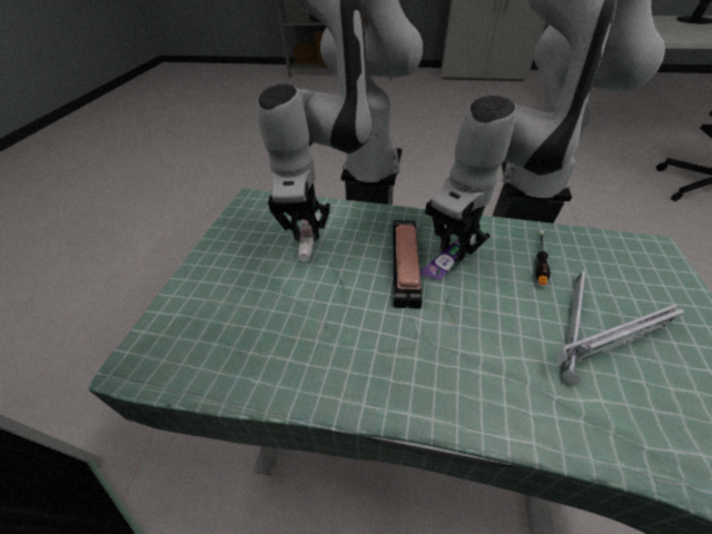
How far away from the viewer does the black folding stand at <403, 302> sit? Measure in centimeters. Roughly is fine.
Answer: 68 centimetres
Find the distance between point <506, 105> and the camera. Measure in centimeters. Roughly is fine.
Answer: 51 centimetres
Which of the pink rounded block at <406, 277> or point <101, 473> is the shorter distance from the camera?
Answer: The pink rounded block at <406, 277>
From where this photo was taken, how far away is point <386, 140>? Measure in centimeters. Roughly is fine.
Answer: 94 centimetres
Which is farther away in this picture, point <560, 146> or point <310, 116>?
Answer: Point <310, 116>
What's the range from the camera to point <478, 184>? Measure in centimeters. Roughly is fine.
Answer: 58 centimetres
Now find how far point <6, 419> is from the pink rounded block at <406, 277>. Measure in centimeters. Roughly is fine.
Answer: 113 centimetres
I want to know how far point <6, 419> is from the camera. Measure in centimeters. Roughly is fine.
Answer: 87 centimetres
